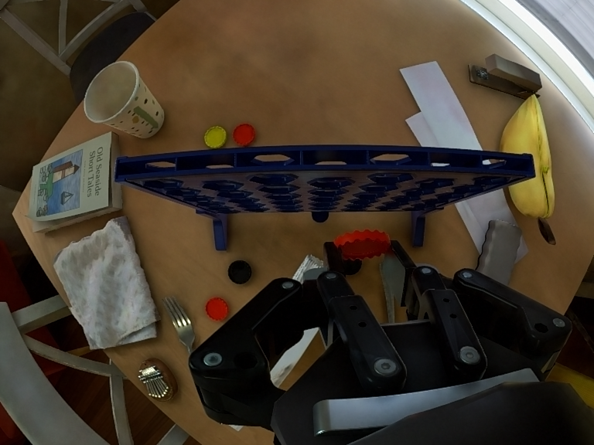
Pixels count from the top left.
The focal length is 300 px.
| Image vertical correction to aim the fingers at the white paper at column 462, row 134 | Up. |
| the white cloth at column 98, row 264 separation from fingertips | 383 mm. |
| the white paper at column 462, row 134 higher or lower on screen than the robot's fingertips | Higher. |
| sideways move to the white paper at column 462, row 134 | 208 mm right. |
